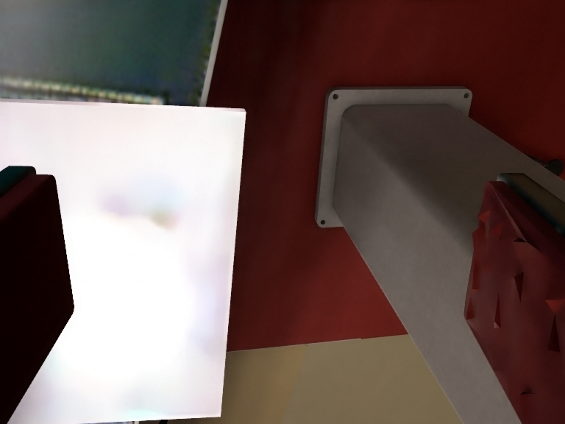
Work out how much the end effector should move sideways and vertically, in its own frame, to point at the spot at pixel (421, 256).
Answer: Aligning the claw with the spot at pixel (421, 256) in gripper coordinates takes 11.9 centimetres right and 17.7 centimetres down.
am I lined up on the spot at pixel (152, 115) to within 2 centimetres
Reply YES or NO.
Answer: NO.
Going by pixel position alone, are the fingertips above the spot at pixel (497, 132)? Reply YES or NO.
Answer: NO.
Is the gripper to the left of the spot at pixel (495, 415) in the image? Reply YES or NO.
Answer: YES.
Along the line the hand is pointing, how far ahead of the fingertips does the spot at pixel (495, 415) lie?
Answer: About 21.4 centimetres.
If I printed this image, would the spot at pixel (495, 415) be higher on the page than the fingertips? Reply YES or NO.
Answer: NO.
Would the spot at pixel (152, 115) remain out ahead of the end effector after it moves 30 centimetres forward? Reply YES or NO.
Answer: NO.
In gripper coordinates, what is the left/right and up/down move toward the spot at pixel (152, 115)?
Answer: The gripper should go 4.3 centimetres left and 1.2 centimetres down.
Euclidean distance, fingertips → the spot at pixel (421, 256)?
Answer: It measures 39.9 centimetres.
